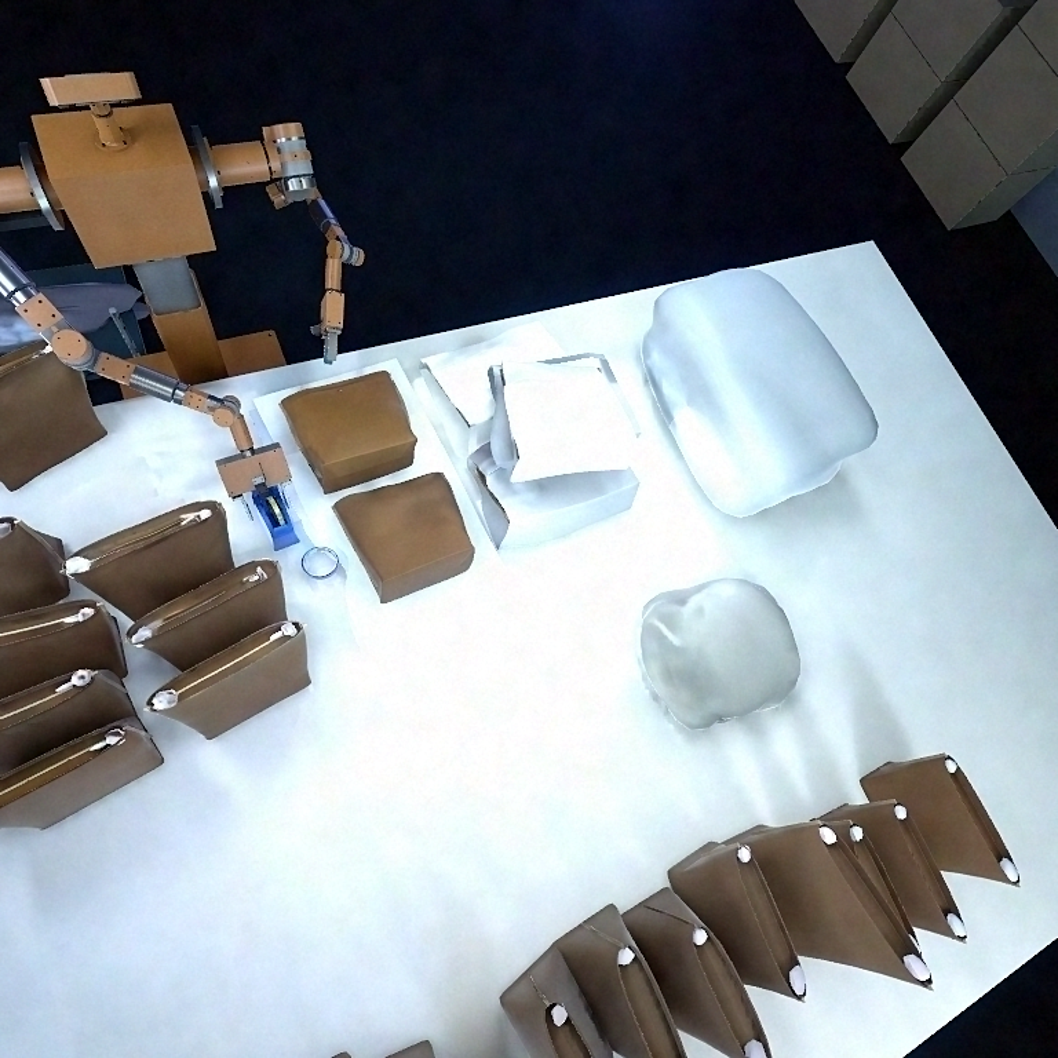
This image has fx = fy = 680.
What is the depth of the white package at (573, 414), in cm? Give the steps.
Real size ≈ 31.5 cm
Opposite edges: (508, 421), (623, 410)
Apparent size = √((623 − 508)² + (421 − 410)²) = 116 px
Depth = focal length × real size ÷ apparent size = 680 × 31.5 ÷ 116 = 184.7 cm
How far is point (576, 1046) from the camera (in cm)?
135.7
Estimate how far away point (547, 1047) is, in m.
1.349
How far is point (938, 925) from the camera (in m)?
1.611
